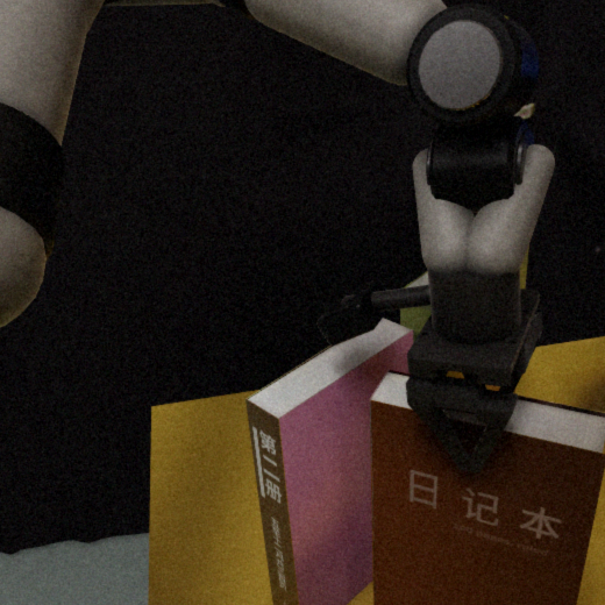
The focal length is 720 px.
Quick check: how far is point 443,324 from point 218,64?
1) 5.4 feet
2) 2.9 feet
2)
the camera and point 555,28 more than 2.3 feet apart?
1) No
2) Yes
2)
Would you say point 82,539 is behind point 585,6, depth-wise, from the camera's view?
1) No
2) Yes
2)
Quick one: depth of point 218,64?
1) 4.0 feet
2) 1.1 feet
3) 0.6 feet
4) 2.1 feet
1)
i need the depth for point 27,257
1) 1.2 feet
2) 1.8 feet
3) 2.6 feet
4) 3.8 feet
1)
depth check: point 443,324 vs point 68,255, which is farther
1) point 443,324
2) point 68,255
2)
